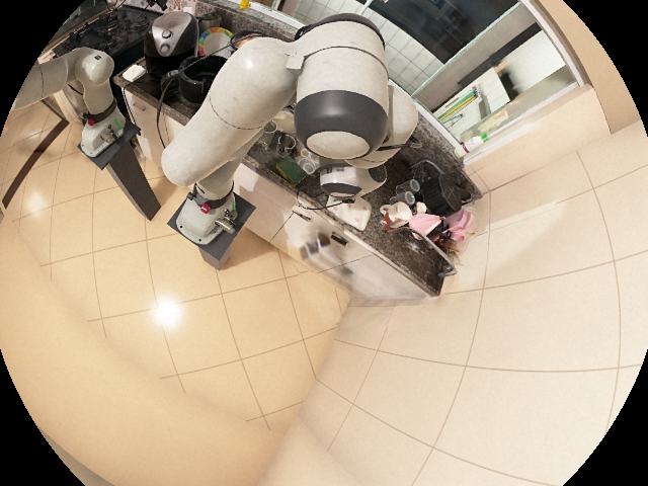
Input: how far away is pixel [183, 411] from the camera in this shot
Don't use digits.
Output: one hundred eight centimetres
Input: Checking: how far is the green sponge near [290, 172] from pixel [363, 53]? Don't use digits.
Output: seventy centimetres
Input: What's the additional depth of pixel [123, 167] compared with pixel [362, 138]? Don't use digits.
Output: fifty-four centimetres
Input: How far does the camera sit from the green sponge near [290, 172]? Don't use digits.
Output: eighty-seven centimetres
Input: Of pixel [135, 164] and pixel [363, 53], which has the smaller depth?
Output: pixel [363, 53]
